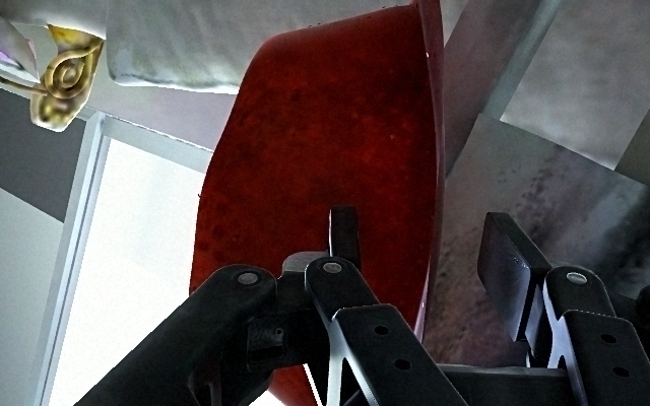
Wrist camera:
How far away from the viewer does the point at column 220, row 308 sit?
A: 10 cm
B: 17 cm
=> A: 10 cm
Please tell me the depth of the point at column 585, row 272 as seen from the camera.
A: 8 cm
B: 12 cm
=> B: 12 cm
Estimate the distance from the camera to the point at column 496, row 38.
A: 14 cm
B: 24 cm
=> B: 24 cm
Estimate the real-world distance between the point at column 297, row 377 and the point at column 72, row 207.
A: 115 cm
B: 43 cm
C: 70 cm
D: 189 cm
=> A: 115 cm
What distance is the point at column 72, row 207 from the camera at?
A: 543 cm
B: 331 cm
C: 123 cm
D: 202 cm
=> C: 123 cm
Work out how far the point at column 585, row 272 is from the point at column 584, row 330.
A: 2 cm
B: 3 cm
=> B: 3 cm
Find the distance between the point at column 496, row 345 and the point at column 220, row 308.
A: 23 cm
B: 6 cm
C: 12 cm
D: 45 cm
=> C: 12 cm
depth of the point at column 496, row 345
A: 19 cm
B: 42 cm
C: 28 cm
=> A: 19 cm
